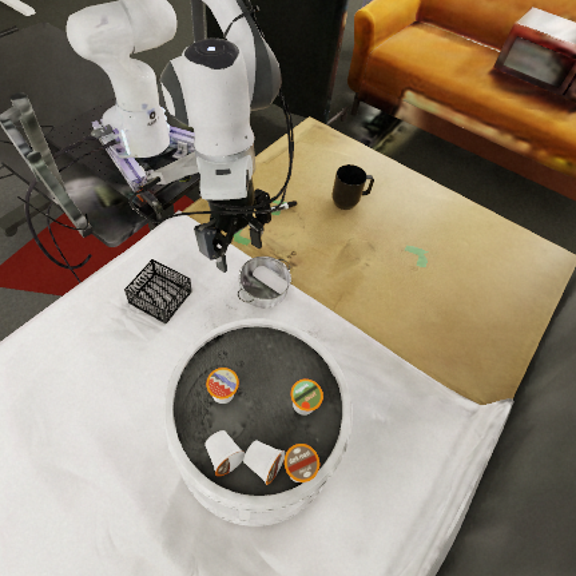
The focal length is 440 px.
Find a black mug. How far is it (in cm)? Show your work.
Pixel: (352, 179)
Endpoints: (344, 209), (358, 167)
Span in the image = sqrt((358 - 344)^2 + (209 - 167)^2) = 44 px
Actual span ≈ 12.2 cm
Depth = focal length * actual span / span in the image = 440 * 12.2 / 44 = 122.0 cm
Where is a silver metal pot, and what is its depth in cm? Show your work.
Pixel: (257, 288)
Endpoints: (264, 256), (264, 308)
Span in the image = 308 - 256 = 52 px
Actual span ≈ 12.9 cm
Depth = focal length * actual span / span in the image = 440 * 12.9 / 52 = 109.2 cm
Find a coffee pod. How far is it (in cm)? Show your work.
Pixel: (223, 392)
Endpoints: (211, 373), (233, 395)
Span in the image = sqrt((233 - 211)^2 + (395 - 373)^2) = 31 px
Actual span ≈ 5.0 cm
Depth = focal length * actual span / span in the image = 440 * 5.0 / 31 = 71.0 cm
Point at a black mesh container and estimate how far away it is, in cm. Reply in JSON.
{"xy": [166, 317], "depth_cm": 97.8}
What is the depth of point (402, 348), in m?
0.99
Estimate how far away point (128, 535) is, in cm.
74.7
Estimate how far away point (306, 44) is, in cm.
225.0
